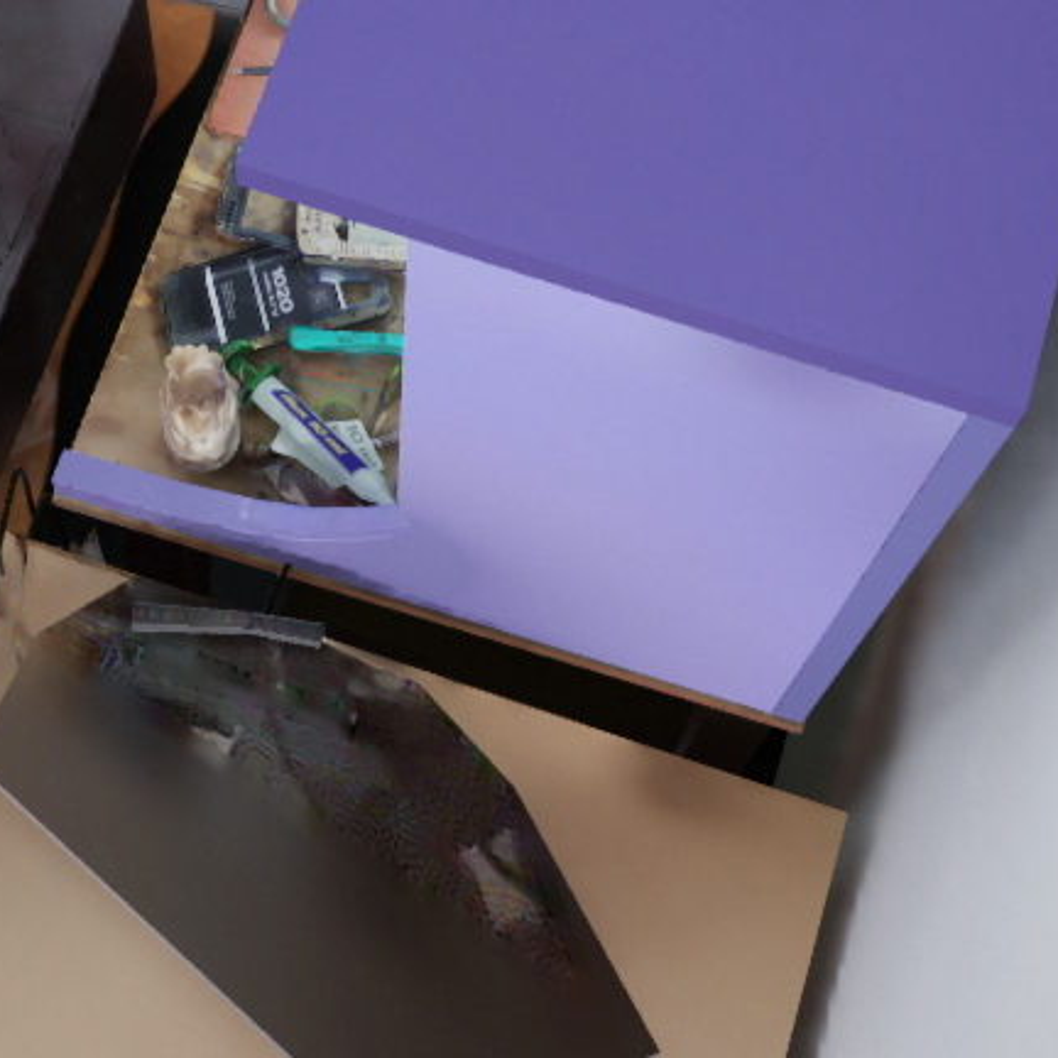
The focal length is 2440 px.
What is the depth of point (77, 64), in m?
1.99
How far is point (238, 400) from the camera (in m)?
1.41
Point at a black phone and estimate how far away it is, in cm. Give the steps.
Location: (270, 287)
Edge pixels: (167, 323), (369, 269)
Apparent size = √((369 - 167)² + (323 - 269)²) = 209 px
True size ≈ 12.3 cm
Depth = focal length · true size / apparent size = 2440 · 12.3 / 209 = 143.6 cm
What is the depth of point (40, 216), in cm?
193.8
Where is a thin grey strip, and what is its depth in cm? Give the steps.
Location: (287, 628)
Edge pixels: (132, 615), (322, 633)
Apparent size = √((322 - 132)² + (633 - 615)²) = 191 px
True size ≈ 10.3 cm
Depth = focal length · true size / apparent size = 2440 · 10.3 / 191 = 131.6 cm
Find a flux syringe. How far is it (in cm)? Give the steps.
Location: (371, 491)
Edge pixels: (225, 347), (368, 501)
Apparent size = √((368 - 225)² + (501 - 347)²) = 210 px
True size ≈ 12.2 cm
Depth = focal length · true size / apparent size = 2440 · 12.2 / 210 = 141.8 cm
